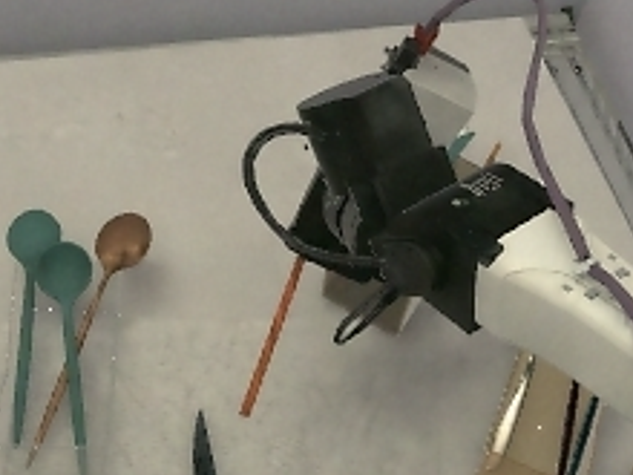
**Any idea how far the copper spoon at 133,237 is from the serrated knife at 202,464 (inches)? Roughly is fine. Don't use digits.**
Seven inches

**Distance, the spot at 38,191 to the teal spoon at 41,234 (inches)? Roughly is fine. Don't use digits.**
Five inches

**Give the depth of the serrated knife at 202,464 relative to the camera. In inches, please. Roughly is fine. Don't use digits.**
Thirty-nine inches

